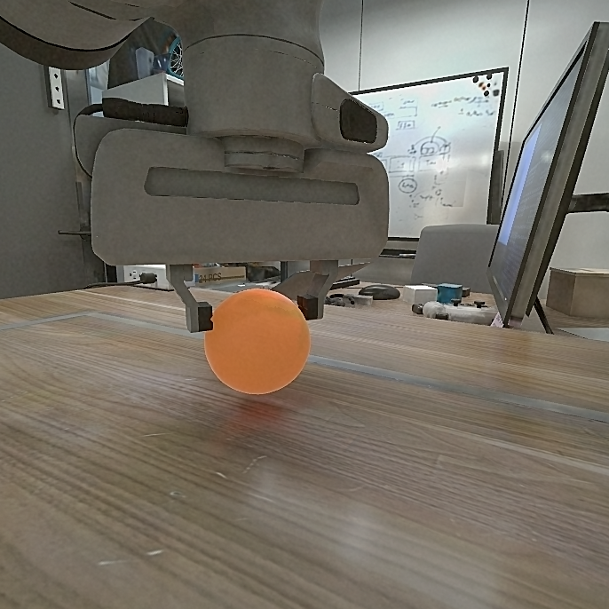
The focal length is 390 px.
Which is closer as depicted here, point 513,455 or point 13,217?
point 513,455

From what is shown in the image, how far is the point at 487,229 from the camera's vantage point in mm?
1554

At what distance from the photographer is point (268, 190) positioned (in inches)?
9.91

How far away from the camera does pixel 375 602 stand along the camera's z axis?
0.446 ft

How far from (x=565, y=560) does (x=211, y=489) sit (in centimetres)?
16.0

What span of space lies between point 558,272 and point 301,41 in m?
0.971

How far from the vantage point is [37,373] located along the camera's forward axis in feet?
1.130

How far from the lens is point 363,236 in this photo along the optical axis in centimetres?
28.7

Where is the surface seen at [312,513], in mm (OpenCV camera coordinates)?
(4, 98, 179)

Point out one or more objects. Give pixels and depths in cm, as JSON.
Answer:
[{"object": "computer mouse", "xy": [377, 295], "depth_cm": 103.7}, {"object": "light brown box", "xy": [593, 294], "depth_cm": 87.1}, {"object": "orange ball", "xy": [247, 348], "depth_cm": 24.8}]

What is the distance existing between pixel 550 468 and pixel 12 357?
46.1 centimetres

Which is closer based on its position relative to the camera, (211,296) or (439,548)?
(439,548)

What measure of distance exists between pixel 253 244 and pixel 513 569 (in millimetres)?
211

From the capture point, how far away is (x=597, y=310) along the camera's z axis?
87.5cm

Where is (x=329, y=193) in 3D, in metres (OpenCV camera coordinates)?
(0.018, -0.078, 0.272)

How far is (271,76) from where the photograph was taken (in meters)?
0.212

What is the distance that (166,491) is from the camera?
0.635ft

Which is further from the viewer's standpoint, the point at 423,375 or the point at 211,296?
the point at 211,296
